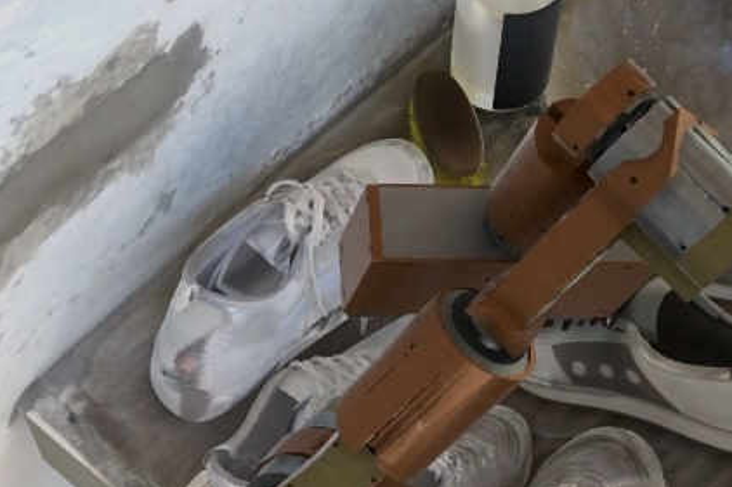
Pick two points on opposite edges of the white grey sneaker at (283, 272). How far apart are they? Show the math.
Real span ≈ 32.0 cm
Edge pixels: (154, 386), (421, 152)
Span in pixels = √((421 - 154)² + (386 - 152)²) = 355 px
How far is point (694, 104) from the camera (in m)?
1.600
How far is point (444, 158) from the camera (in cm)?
137.6
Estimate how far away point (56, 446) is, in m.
1.328
